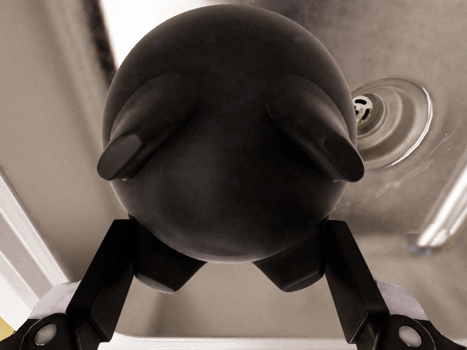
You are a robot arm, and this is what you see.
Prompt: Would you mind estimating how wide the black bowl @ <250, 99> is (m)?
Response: 0.065 m

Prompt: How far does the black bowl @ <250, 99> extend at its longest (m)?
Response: 0.095 m

